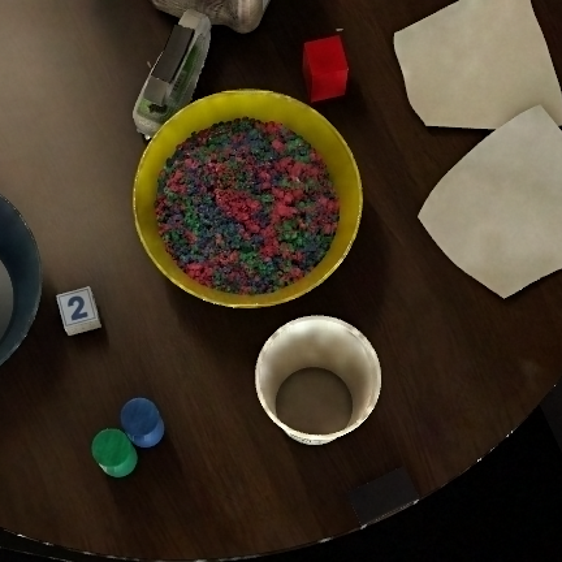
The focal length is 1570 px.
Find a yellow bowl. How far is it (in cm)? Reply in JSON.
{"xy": [249, 102], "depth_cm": 122.8}
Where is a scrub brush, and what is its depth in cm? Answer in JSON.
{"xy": [178, 64], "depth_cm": 122.7}
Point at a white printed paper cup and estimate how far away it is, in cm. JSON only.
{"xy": [316, 370], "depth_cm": 122.4}
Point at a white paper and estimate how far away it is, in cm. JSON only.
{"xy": [527, 221], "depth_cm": 125.5}
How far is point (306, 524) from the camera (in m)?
1.199
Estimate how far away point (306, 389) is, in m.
1.220
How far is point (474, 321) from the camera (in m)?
1.237
